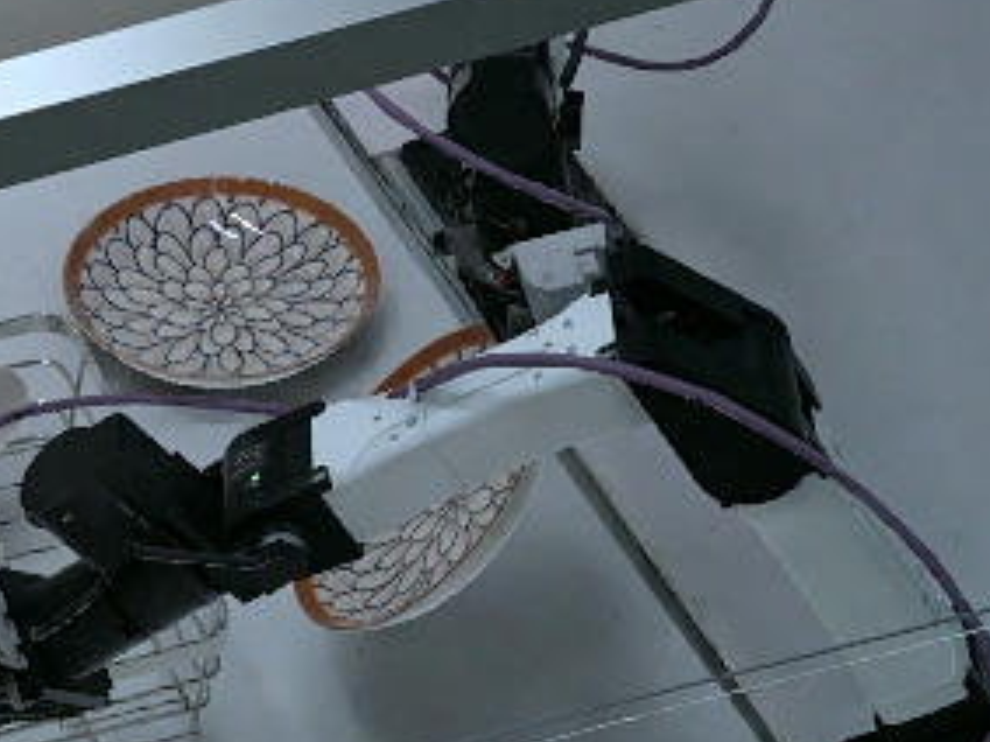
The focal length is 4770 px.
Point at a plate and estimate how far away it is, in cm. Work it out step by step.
Pixel: (292, 285)
Edge pixels: (63, 281), (380, 281)
Size in the image = 380 - 63 = 317 px
Real size ≈ 20.4 cm
Distance from the camera = focal length * real size / size in the image = 4770 * 20.4 / 317 = 307.0 cm
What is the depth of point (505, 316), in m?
2.715
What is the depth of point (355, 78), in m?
1.618
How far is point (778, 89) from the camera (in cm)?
327.5
